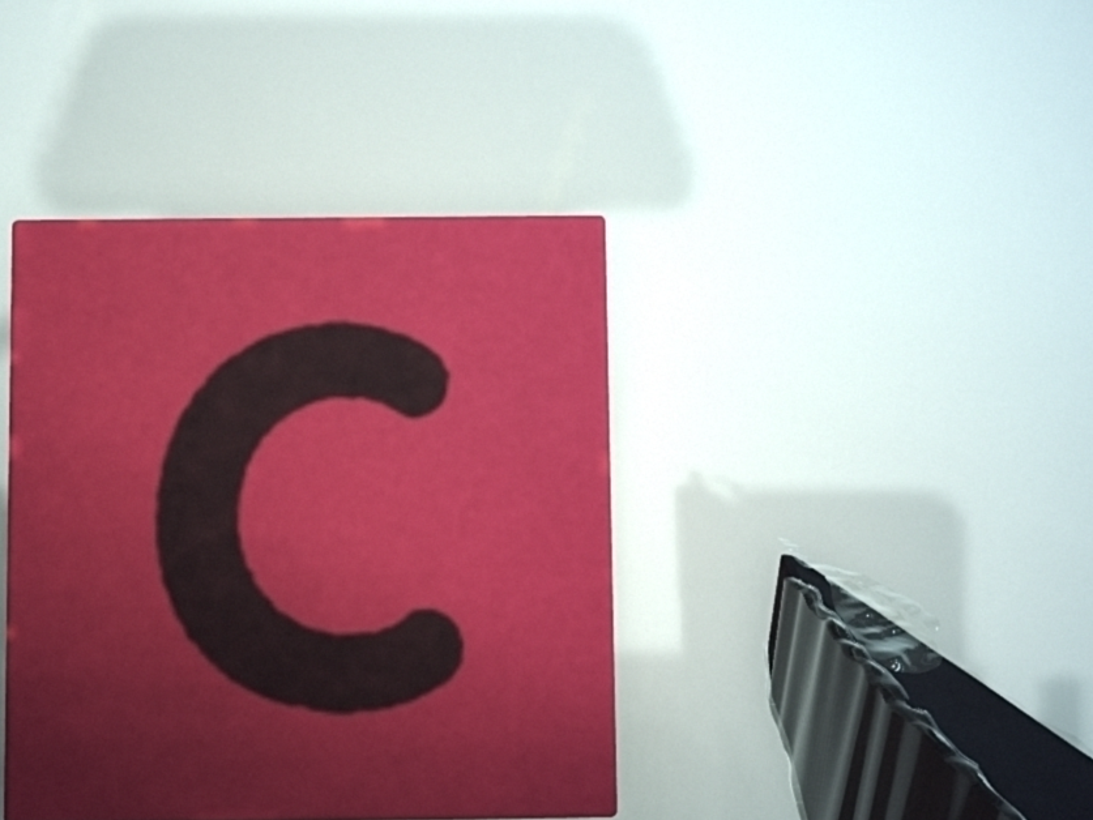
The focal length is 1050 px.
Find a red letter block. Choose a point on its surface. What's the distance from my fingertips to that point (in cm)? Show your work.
Where the fingertips would meet: pixel (375, 606), depth ≈ 10.3 cm
Red letter block: pixel (314, 457), depth ≈ 8.7 cm
Ahead = object depth − fingertip depth = 8.7 − 10.3 = -1.6 cm
Right of the fingertips ≈ -0.4 cm
Down from the fingertips ≈ -1.6 cm
Straight-line distance = √(ahead² + right² + down²) = √((-1.6)² + (-0.4)² + (-1.6)²) = 2.3 cm
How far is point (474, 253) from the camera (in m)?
0.088
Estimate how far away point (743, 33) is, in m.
0.142
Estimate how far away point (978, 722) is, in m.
0.072
